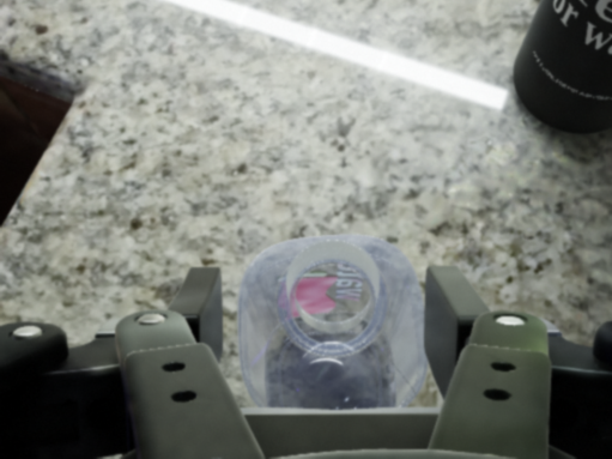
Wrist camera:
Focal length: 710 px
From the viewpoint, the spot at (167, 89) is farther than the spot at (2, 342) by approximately 12.1in.
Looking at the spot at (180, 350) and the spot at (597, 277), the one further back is the spot at (597, 277).
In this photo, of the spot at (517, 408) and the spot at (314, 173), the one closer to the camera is the spot at (517, 408).
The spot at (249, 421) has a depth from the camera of 3.5in.
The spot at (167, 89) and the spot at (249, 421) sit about 13.9in from each other.
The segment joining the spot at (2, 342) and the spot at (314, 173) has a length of 11.6in.
